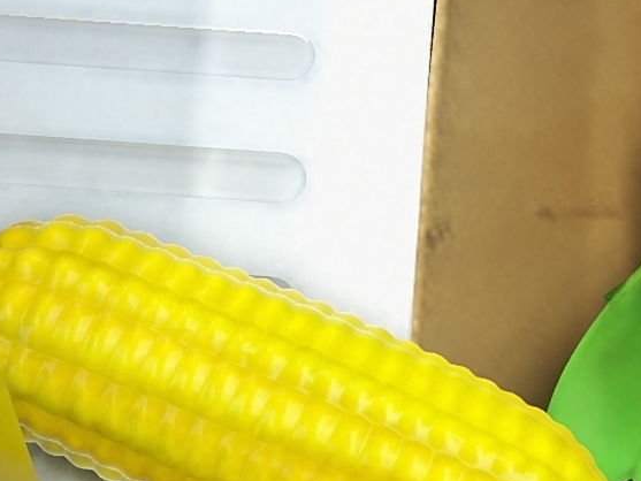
Query: Camera-to-point (372, 421) range?
Result: Its depth is about 0.539 meters.
Query: How far away from the viewer does the yellow corn toy at (256, 464) sit?
Result: It's 0.540 meters away.
Query: Determine whether point (1, 249) is located at a distance greater than 1 meter from the camera.
Result: no
